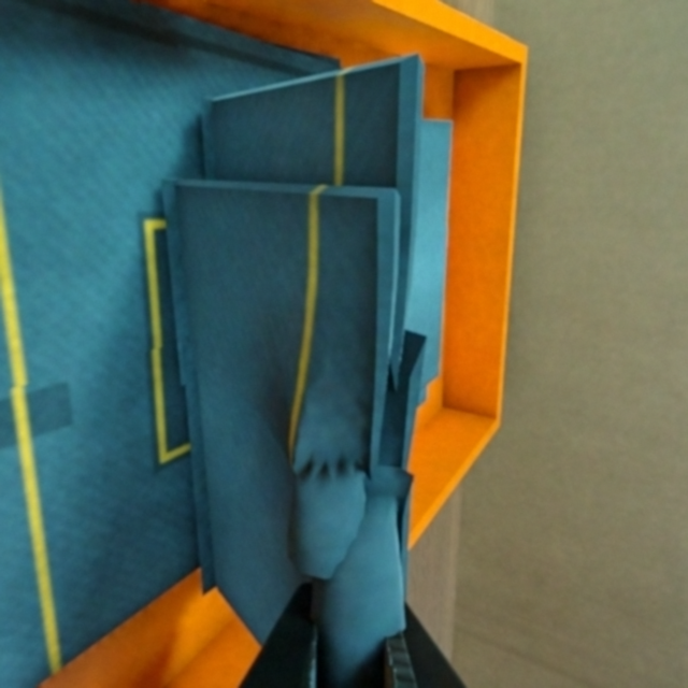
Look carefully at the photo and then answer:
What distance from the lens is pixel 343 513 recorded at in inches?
2.90

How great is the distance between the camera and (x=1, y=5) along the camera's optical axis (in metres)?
0.098

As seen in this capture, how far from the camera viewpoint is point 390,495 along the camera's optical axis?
79 millimetres

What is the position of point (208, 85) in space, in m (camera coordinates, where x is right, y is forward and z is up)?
(-0.034, 0.140, 0.065)

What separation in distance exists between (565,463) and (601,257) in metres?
0.144

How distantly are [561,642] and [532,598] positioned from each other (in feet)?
0.127

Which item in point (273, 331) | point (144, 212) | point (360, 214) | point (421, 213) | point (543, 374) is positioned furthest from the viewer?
point (543, 374)

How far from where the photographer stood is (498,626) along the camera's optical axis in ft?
1.484

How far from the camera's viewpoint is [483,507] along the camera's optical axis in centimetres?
43.1

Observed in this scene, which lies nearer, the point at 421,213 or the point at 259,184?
the point at 259,184

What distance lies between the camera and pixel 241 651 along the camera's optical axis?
0.184 meters

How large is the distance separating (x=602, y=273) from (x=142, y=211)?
0.298 m

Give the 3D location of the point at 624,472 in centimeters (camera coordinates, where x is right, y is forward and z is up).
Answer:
(18.5, 36.8, -8.5)

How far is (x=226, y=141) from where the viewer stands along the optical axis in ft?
0.416

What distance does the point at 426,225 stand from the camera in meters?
0.246

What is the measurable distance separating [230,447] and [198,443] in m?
0.020

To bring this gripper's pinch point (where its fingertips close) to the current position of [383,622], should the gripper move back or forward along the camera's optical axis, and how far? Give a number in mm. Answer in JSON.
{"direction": "back", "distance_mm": 18}

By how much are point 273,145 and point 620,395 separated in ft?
1.056

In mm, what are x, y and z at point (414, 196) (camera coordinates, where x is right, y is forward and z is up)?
(10, 77, 21)

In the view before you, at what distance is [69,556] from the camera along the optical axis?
0.413 feet

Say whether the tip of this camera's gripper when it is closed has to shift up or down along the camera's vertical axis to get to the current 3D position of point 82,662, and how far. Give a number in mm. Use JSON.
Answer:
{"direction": "down", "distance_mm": 39}

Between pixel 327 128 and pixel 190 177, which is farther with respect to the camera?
pixel 190 177

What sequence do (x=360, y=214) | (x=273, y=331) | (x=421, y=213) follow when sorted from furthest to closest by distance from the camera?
(x=421, y=213) → (x=273, y=331) → (x=360, y=214)

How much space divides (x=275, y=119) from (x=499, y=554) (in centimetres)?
41.1

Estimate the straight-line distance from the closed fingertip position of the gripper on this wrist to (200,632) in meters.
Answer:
0.120

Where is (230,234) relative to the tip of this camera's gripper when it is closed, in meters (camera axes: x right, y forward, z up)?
(-0.024, 0.023, 0.065)

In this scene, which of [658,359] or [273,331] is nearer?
[273,331]
